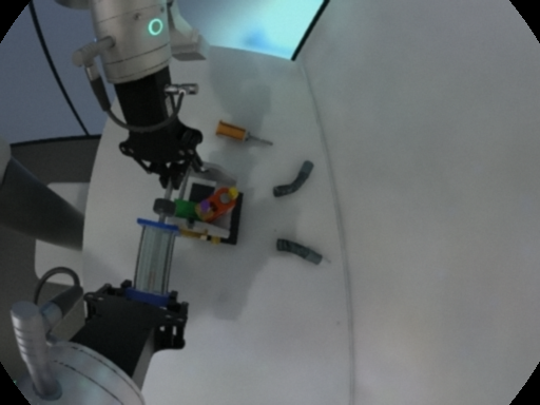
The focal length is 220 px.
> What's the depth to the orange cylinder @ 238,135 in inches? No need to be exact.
Approximately 19 inches.
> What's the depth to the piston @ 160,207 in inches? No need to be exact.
Approximately 8 inches.
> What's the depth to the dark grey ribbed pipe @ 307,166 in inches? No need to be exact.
Approximately 21 inches.
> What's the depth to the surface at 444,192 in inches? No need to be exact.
Approximately 11 inches.
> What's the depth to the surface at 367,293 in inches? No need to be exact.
Approximately 17 inches.
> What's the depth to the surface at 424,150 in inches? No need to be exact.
Approximately 12 inches.
